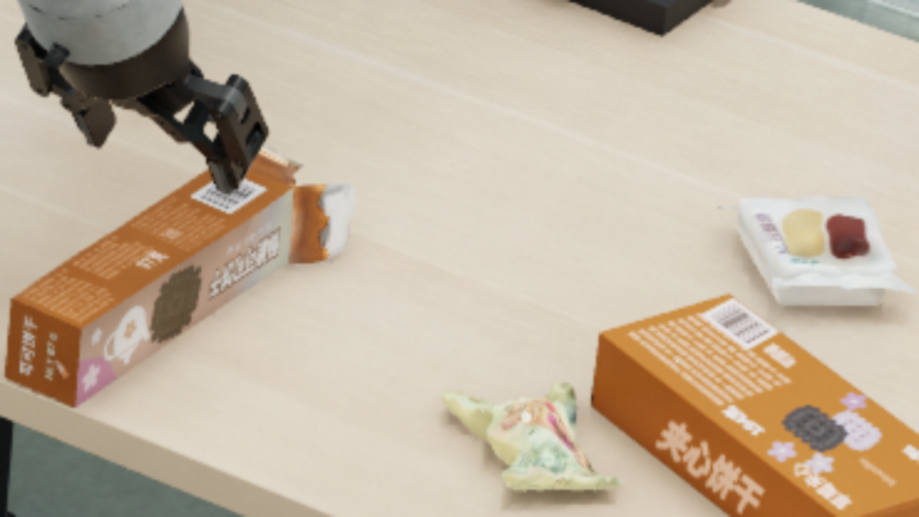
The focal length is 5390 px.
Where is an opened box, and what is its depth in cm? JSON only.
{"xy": [182, 279], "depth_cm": 302.6}
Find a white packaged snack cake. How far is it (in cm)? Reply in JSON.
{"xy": [818, 239], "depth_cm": 312.6}
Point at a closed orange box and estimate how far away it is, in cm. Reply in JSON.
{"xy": [716, 381], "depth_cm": 294.8}
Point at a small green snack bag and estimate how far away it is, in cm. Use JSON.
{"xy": [522, 441], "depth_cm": 293.1}
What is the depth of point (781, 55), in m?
3.383
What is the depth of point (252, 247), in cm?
308.0
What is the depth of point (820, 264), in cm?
310.3
